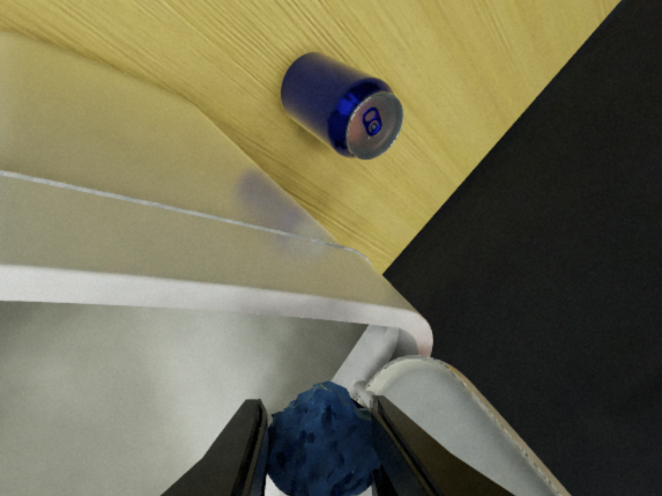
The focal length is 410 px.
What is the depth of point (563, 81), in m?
0.55
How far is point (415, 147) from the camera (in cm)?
51.4
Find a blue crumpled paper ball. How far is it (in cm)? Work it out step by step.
Position in the image: (314, 452)
Edges: (288, 404), (357, 495)
Size in pixels = sqrt((357 - 288)**2 + (495 - 404)**2) = 114 px
Real size ~ 2.8 cm
Depth = focal length * real size / size in pixels = 410 * 2.8 / 114 = 10.1 cm
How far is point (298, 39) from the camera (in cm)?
37.1
